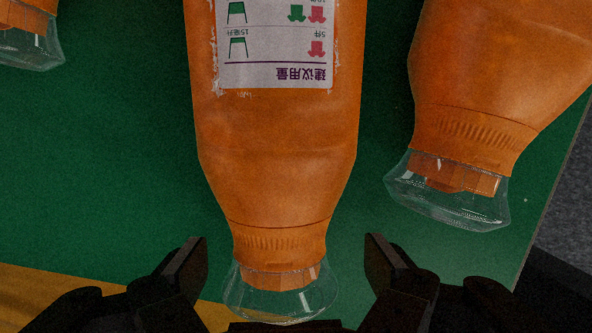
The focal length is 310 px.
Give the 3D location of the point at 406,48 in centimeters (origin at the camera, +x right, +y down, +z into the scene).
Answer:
(6.6, -7.0, 18.3)

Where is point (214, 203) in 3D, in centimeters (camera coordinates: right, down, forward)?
(-5.2, 2.3, 19.4)

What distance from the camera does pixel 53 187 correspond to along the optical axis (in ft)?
0.623

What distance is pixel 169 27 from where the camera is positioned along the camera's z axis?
17.7 centimetres

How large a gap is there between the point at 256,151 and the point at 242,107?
2.1 centimetres

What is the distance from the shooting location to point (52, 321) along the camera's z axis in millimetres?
83

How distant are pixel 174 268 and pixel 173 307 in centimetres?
3.5

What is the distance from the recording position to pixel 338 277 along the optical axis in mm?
205

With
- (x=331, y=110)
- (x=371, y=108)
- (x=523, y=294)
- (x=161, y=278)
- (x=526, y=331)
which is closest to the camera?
(x=526, y=331)

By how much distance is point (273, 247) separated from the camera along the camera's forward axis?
0.139 metres

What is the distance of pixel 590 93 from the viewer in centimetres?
19.0

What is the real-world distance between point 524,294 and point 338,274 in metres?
0.642

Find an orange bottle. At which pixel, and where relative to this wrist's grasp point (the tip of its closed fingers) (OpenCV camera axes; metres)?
(247, 64), offset (-0.015, -0.083, -0.028)

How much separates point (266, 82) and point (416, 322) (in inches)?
3.83

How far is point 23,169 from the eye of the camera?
18.8 centimetres

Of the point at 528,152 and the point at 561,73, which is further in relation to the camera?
the point at 528,152

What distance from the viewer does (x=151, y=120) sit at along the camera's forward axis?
0.185m

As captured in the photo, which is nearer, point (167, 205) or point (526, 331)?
point (526, 331)
